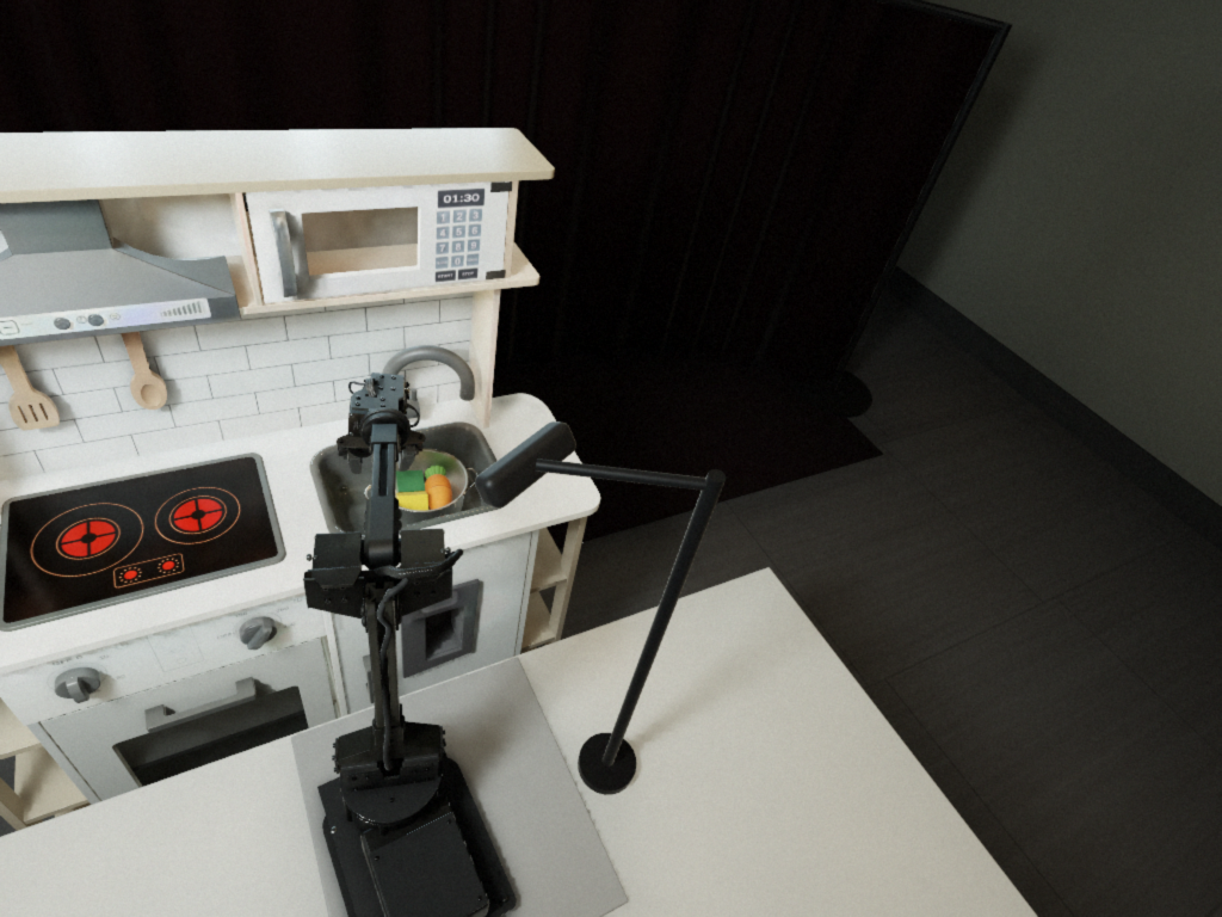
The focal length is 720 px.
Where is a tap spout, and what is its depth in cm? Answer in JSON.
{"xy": [405, 356], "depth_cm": 96.2}
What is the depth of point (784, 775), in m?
0.90
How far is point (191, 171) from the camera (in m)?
0.68
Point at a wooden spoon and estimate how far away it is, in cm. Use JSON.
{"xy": [152, 394], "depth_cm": 86.8}
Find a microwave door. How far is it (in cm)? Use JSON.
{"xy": [389, 251], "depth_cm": 80.7}
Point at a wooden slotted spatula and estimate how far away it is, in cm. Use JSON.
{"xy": [31, 397], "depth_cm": 79.9}
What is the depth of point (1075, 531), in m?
2.00
